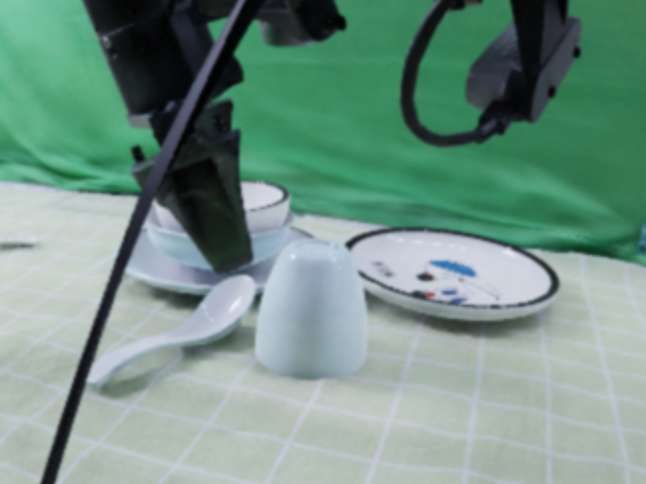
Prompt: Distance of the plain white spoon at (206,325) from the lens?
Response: 455 millimetres

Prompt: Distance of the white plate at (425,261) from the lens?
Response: 604 millimetres

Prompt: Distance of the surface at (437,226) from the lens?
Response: 706 millimetres

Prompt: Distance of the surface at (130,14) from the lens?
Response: 325 millimetres

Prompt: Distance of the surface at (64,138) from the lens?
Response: 814 millimetres

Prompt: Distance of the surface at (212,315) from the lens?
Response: 461 millimetres

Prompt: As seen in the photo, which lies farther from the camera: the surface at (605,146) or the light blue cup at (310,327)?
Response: The surface at (605,146)

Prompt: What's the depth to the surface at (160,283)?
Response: 483 millimetres

